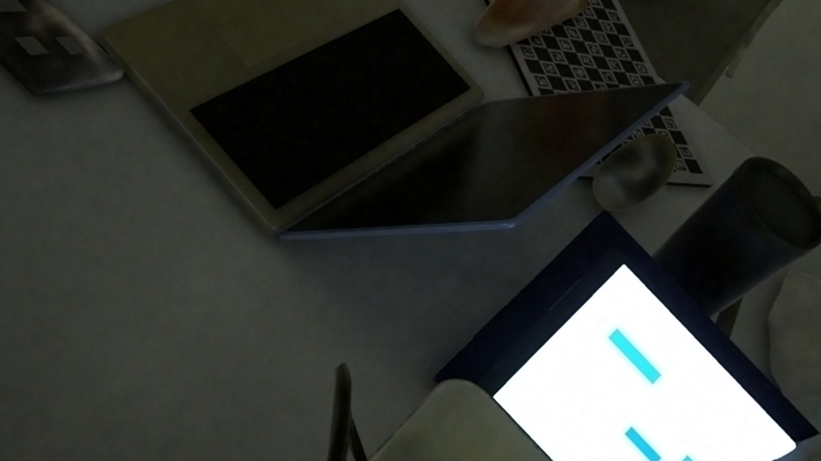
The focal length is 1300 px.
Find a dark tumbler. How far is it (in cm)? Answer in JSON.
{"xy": [727, 260], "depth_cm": 105.8}
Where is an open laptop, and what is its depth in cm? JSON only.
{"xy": [339, 58], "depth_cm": 115.8}
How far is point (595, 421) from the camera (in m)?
1.019
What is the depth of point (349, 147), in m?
1.096
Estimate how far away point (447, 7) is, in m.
1.321
